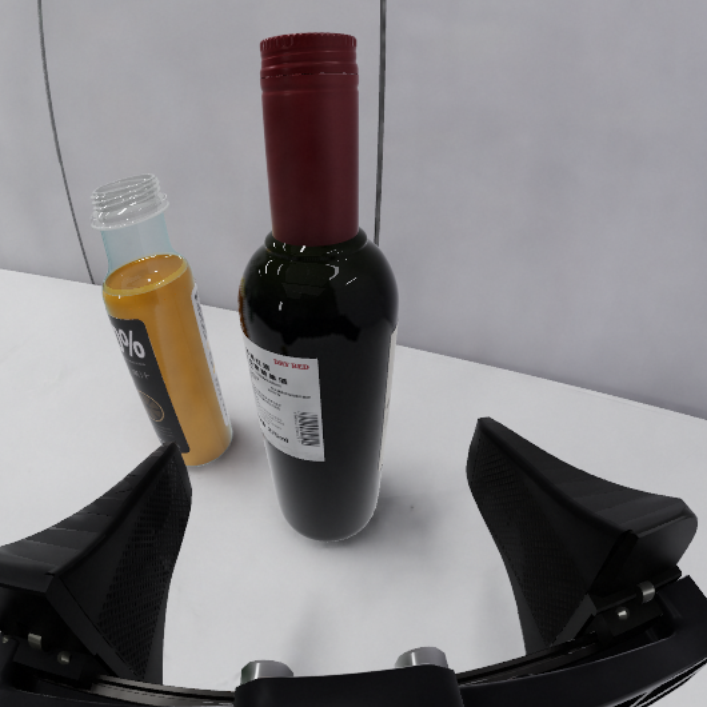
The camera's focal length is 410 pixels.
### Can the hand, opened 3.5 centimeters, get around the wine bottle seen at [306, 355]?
no

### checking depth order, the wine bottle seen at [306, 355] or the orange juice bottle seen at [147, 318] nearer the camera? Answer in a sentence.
Out of the wine bottle seen at [306, 355] and the orange juice bottle seen at [147, 318], closest to the camera is the wine bottle.

